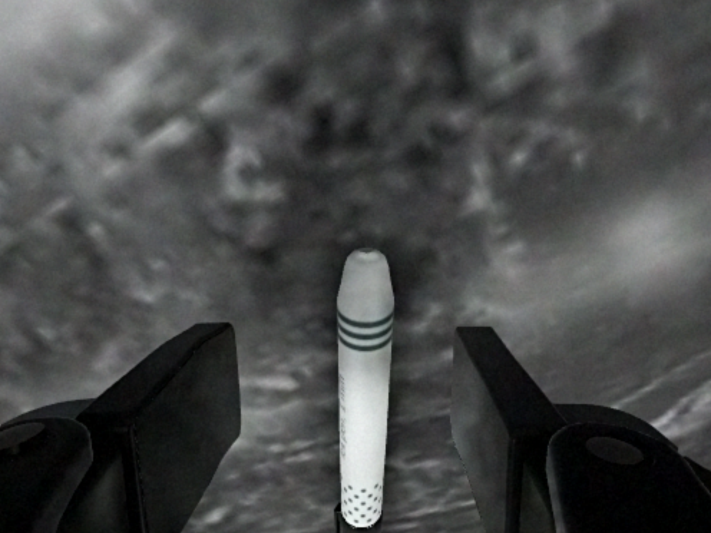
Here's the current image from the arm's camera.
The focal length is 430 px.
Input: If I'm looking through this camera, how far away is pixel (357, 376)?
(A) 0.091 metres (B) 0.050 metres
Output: A
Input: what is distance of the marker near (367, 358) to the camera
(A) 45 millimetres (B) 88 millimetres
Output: B
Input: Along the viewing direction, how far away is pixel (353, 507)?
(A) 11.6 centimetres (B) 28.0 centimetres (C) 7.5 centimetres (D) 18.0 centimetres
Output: A
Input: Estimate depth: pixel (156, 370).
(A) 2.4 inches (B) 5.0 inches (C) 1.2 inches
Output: A
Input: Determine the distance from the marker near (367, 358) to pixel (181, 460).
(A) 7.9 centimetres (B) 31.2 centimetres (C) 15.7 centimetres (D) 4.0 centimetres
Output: D
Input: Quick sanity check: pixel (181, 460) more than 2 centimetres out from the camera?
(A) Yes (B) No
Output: A
